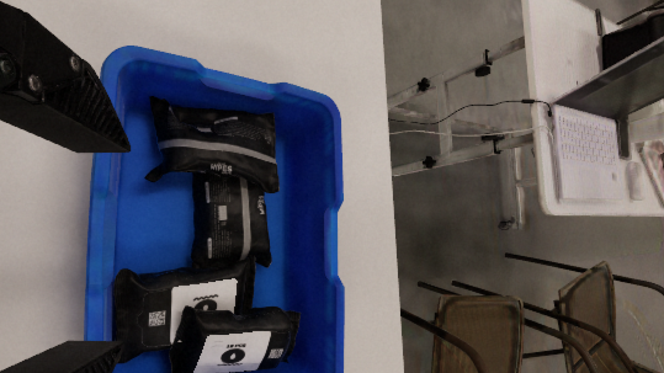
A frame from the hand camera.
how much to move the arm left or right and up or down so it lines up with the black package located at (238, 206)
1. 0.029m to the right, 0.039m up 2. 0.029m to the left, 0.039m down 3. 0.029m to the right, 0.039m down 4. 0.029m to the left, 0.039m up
1
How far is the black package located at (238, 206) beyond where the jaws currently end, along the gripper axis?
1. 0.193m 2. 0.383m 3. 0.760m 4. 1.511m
1
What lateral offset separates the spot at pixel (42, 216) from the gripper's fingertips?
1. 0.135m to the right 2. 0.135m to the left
2
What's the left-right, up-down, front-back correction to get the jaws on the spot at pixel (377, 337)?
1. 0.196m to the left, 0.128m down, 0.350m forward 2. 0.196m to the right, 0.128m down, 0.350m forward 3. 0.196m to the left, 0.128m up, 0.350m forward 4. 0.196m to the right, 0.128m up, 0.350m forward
2
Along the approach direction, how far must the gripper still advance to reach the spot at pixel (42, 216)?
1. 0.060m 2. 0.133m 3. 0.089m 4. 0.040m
2
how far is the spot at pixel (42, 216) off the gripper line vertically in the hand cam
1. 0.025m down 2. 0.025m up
2
